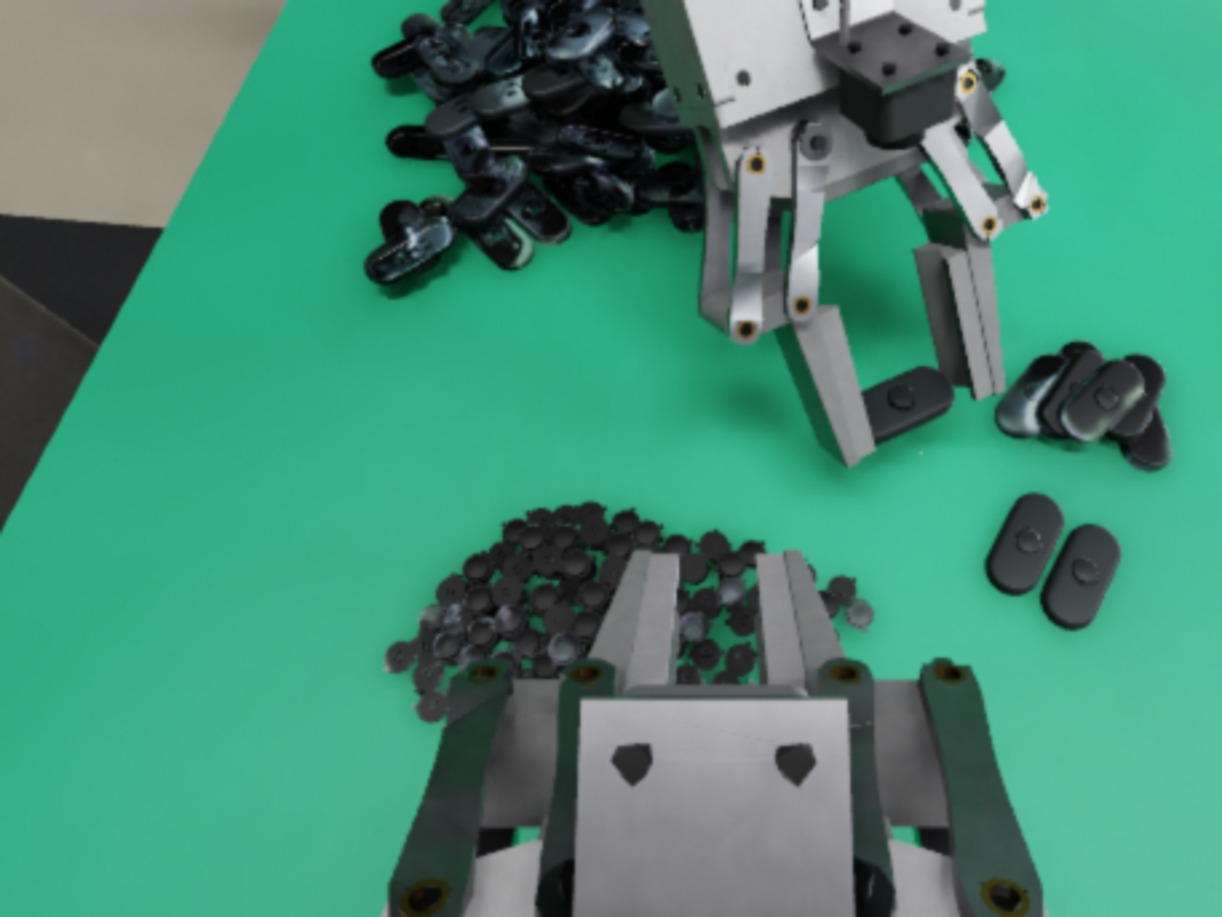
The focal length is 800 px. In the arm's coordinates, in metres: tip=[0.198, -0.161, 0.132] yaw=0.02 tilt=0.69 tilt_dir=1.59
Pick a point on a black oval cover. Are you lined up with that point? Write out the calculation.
Black oval cover: pixel (1070, 616)
Where the gripper would land, going straight down: (718, 650)
Offset right in the picture ≈ 0.134 m
Offset up in the picture ≈ 0.012 m
Picture right, in the arm's axes = (cos(yaw), sin(yaw)) = (cos(0.02), sin(0.02)) = (1.000, 0.020)
Picture up, in the arm's axes = (-sin(yaw), cos(yaw)) = (-0.020, 1.000)
Move = offset right × picture right + offset up × picture up = 0.134 × (1.000, 0.020) + 0.012 × (-0.020, 1.000) = (0.134, 0.015) m
New position = tip + move = (0.198, -0.161) + (0.134, 0.015) = (0.332, -0.146) m
Length of the move = √(0.134² + 0.015²) = 0.135 m
Lined up (within 0.02 m)? 0.135 ≥ 0.02, so no
